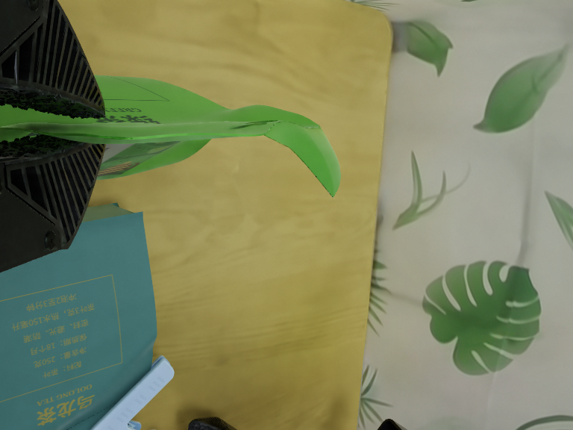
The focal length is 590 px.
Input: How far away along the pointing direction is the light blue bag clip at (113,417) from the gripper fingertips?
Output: 240 mm
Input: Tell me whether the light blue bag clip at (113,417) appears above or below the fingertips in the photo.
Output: below
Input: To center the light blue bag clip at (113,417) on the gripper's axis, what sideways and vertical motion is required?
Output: 112 mm to the left, then 237 mm down
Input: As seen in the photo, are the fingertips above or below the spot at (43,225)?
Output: above
